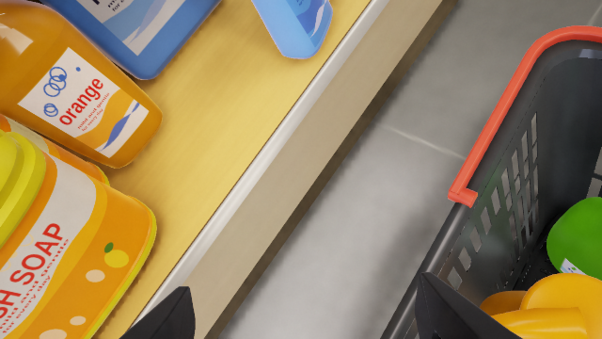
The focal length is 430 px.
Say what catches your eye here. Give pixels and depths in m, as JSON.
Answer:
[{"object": "orange pump soap bottle", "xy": [95, 106], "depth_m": 0.360}]

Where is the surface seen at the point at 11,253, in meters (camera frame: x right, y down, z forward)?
(-0.175, 0.051, 0.262)

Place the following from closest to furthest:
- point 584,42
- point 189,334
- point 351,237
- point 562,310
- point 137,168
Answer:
point 189,334
point 562,310
point 584,42
point 137,168
point 351,237

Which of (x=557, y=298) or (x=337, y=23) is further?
(x=337, y=23)

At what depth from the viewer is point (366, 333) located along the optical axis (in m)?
0.422

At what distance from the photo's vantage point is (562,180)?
35.7cm

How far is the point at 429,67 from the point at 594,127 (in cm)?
25.4

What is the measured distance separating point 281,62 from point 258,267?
0.739ft

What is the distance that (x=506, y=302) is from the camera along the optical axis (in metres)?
0.250

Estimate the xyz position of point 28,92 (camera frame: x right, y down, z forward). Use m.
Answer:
(-0.201, -0.057, 0.319)

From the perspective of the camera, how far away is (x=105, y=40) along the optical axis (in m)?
0.398

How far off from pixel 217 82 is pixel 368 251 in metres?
0.233

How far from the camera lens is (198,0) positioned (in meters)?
0.445

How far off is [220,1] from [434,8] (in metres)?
0.223

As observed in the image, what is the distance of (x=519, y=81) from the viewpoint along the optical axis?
0.260 metres

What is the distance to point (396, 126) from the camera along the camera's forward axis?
511 millimetres

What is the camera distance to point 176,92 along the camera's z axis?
17.30 inches

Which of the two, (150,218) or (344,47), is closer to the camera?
(150,218)
